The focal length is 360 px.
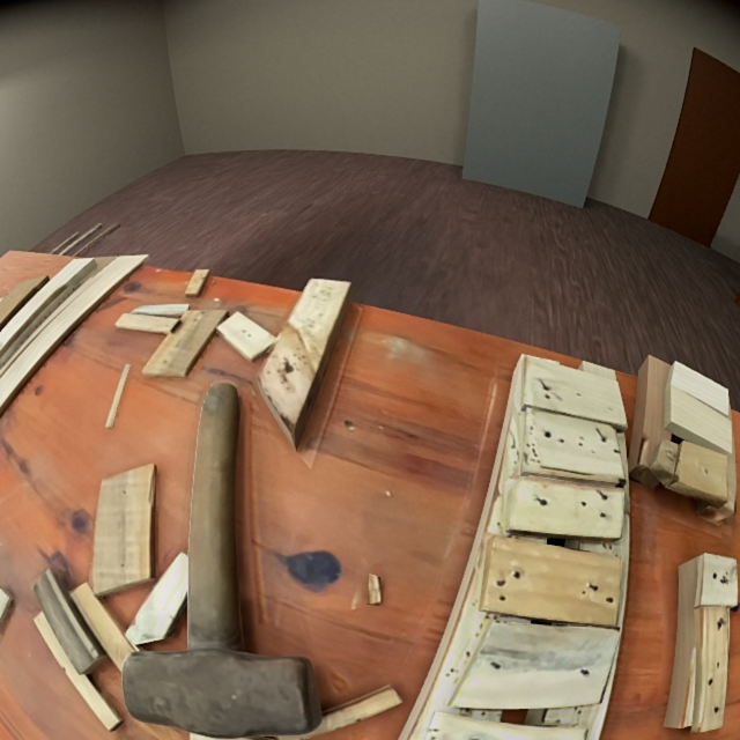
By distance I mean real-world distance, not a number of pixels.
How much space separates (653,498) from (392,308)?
4.799ft

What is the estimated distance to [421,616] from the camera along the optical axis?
196mm

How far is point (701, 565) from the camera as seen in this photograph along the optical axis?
0.16 m

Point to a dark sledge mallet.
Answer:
(251, 703)

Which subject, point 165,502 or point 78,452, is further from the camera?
point 78,452

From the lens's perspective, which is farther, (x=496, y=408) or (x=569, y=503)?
(x=496, y=408)

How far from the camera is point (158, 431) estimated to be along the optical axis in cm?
28.9

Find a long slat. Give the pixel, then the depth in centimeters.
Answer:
(69,318), 39.2 centimeters

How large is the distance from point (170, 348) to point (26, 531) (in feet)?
0.82

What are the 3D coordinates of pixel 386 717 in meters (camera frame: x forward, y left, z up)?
(0.149, -0.010, -0.212)

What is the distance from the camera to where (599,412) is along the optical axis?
10.39 inches

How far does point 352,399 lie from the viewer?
1.044ft

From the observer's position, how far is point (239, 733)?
0.11m

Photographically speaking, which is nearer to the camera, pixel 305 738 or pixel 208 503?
pixel 305 738

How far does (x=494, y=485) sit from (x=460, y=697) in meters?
0.15

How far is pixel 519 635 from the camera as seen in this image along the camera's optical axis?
0.519 feet

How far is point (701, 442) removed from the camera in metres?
0.24

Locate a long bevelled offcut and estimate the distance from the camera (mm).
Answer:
[279,383], 296 mm

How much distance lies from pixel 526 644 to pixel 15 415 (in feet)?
1.80

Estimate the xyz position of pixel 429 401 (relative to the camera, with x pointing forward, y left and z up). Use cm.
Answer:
(31.7, -5.3, -2.8)
